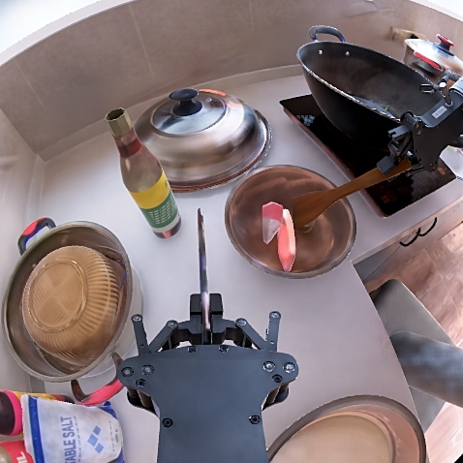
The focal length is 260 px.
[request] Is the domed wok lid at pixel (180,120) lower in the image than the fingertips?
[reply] No.
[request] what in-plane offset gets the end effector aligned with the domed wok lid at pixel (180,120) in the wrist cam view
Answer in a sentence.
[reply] Move 1.4in to the left and 4.4in up to align with the domed wok lid at pixel (180,120).
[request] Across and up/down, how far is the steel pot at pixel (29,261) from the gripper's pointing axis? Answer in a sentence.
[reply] The sideways and vertical offset from the gripper's axis to the steel pot at pixel (29,261) is 12.1in to the left and 3.8in down.
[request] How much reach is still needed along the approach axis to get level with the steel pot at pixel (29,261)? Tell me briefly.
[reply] Looks like 8.1in.
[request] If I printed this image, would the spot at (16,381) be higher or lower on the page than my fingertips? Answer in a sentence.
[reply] In the image, the spot at (16,381) appears lower than the fingertips.
